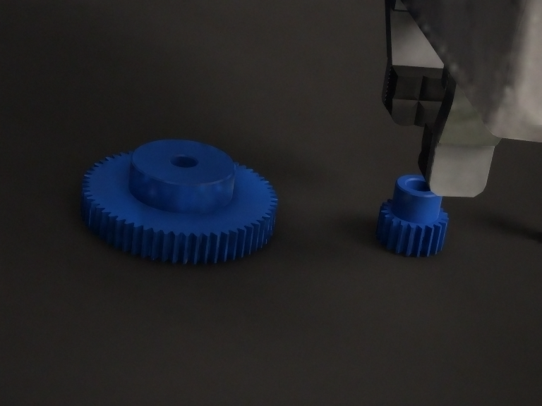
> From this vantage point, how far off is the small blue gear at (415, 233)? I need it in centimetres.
45.9
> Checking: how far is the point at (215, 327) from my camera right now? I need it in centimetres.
40.8
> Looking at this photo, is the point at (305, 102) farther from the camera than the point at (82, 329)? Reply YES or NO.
YES
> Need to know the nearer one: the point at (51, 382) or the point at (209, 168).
point at (51, 382)
